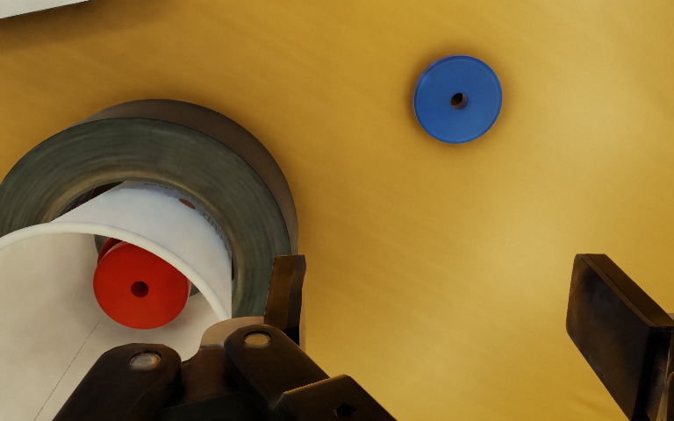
The approach-axis offset between the TCP and the blue disc at (486, 108) is 12.5 centimeters.
The approach-axis offset between the TCP and the spot at pixel (399, 174) is 13.5 centimeters.
The forward offset of the spot at pixel (377, 292) from the gripper's fingertips along the approach axis is 13.4 centimeters.
Lining the jaws up with the blue disc at (486, 108) requires a translation of 4.2 centimeters to the right and 1.9 centimeters up.
Measured at the fingertips, my distance to the spot at pixel (82, 274) is 17.6 centimeters.
